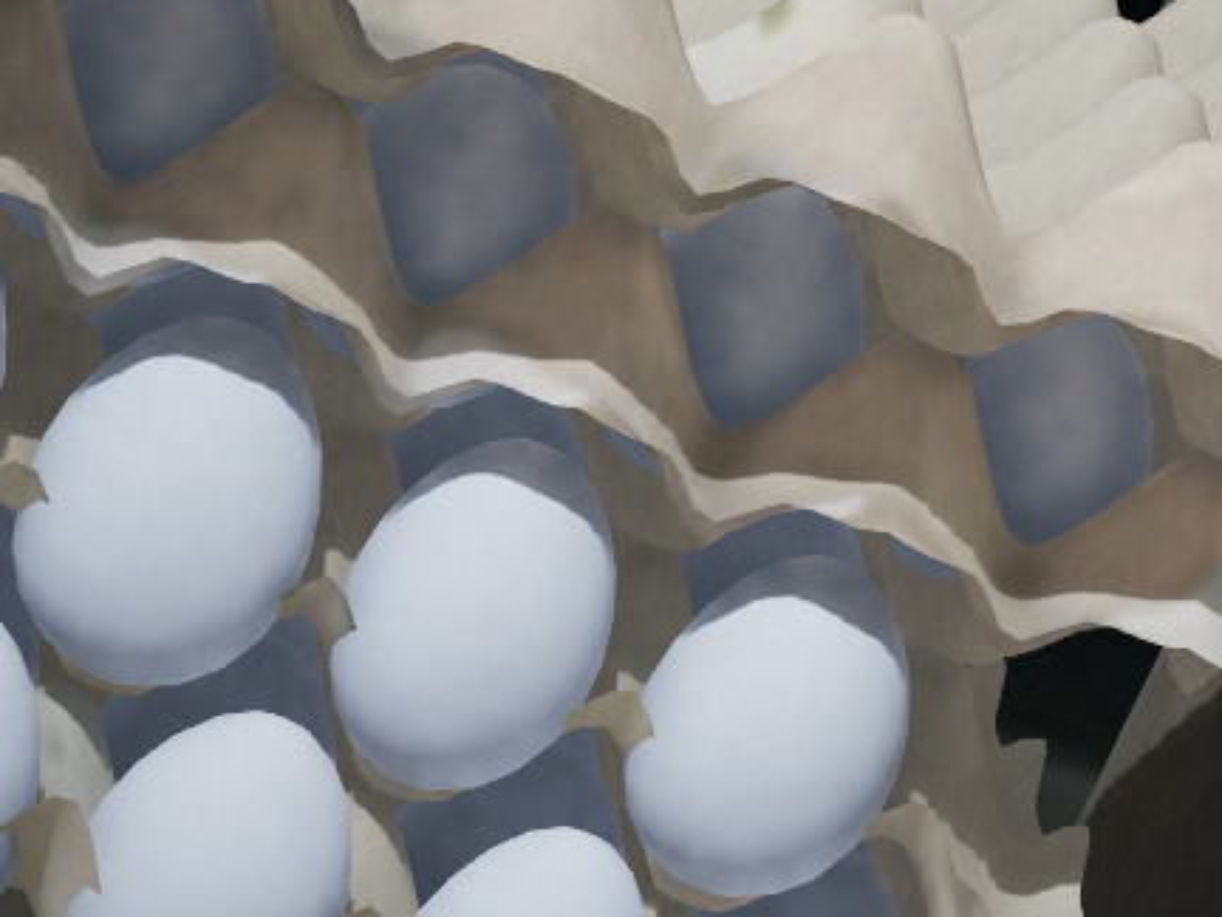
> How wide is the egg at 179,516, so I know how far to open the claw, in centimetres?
4.3
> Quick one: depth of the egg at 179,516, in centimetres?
97.1
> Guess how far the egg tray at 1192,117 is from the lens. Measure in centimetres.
102.0
